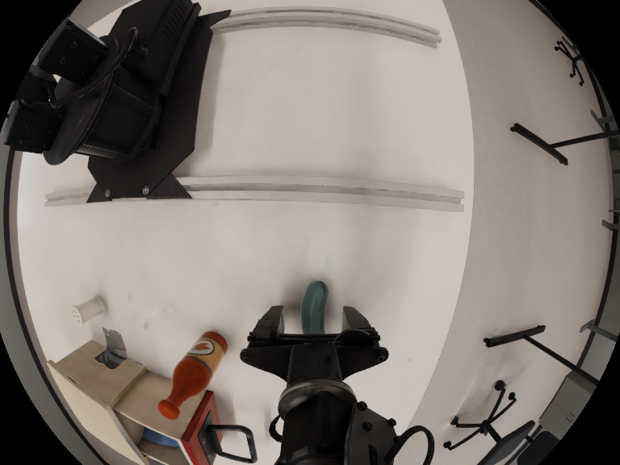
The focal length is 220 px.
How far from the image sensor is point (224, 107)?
189mm

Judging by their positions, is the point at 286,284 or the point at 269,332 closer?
the point at 269,332

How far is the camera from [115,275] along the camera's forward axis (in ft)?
0.67

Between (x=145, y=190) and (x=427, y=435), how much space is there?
0.25 metres

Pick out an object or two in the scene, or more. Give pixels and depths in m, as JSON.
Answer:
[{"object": "red bottle", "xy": [188, 368], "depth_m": 0.141}, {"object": "wooden drawer box", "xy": [111, 381], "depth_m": 0.156}, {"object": "green cucumber", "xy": [318, 297], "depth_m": 0.183}]

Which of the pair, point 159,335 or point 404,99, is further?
point 159,335

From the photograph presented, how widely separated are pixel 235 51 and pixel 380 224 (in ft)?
0.80

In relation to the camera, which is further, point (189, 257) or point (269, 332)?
point (189, 257)

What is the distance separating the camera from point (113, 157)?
15.0 centimetres

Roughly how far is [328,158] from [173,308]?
0.23 metres

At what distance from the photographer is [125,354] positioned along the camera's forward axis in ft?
0.69

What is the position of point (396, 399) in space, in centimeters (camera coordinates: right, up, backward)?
(11.3, -21.7, -22.0)

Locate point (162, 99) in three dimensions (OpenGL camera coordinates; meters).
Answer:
(-0.143, 0.128, -0.157)

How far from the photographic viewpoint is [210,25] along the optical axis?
0.16 meters

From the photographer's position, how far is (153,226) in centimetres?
19.9

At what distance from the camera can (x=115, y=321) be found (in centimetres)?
21.0

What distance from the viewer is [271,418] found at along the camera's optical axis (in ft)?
0.73

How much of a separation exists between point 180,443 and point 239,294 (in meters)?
0.19
